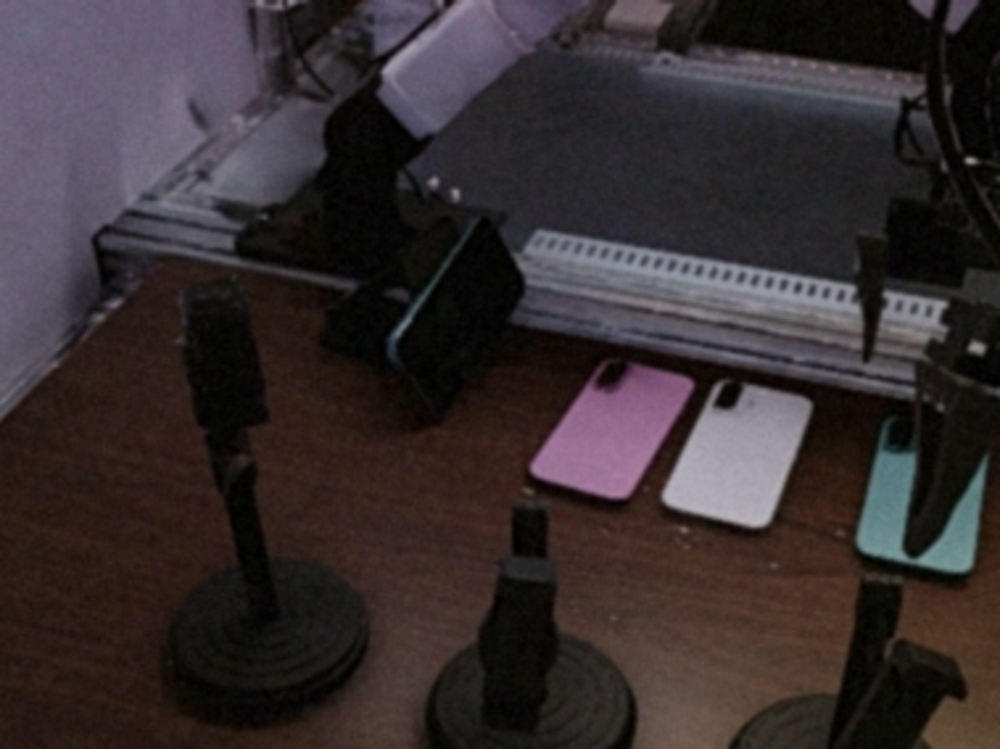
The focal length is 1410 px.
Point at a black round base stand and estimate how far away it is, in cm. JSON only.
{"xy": [233, 631], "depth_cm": 78.6}
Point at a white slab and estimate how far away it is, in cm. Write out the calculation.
Position in the image: (742, 476)
Endpoints: (688, 437), (788, 475)
Size in the image = √((788 − 688)² + (475 − 437)²) = 107 px
Real size ≈ 7.2 cm
Depth = focal length × real size ÷ size in the image = 1410 × 7.2 ÷ 107 = 94.9 cm
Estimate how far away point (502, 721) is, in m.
0.619
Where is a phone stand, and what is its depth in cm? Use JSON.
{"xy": [365, 330], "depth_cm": 103.6}
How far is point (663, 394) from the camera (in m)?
0.978
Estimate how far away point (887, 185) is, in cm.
121.9
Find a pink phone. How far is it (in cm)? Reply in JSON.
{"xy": [602, 420], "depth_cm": 95.5}
